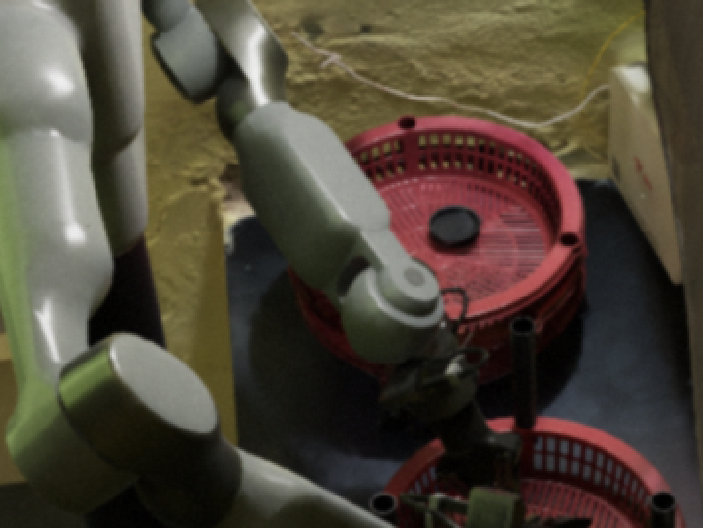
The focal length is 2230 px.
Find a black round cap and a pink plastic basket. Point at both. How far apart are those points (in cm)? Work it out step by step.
Black round cap: pixel (449, 231), depth ~ 238.7 cm
Pink plastic basket: pixel (473, 188), depth ~ 244.7 cm
Gap across the image ~ 5.9 cm
Depth gap = 244.7 - 238.7 = 6.0 cm
Distance = sqrt(gap across the image**2 + depth gap**2) = sqrt(5.9**2 + 6.0**2) = 8.4 cm
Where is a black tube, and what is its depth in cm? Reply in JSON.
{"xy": [662, 527], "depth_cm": 201.5}
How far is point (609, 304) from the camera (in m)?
2.466
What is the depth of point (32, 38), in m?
1.699
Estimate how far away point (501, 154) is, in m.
2.445
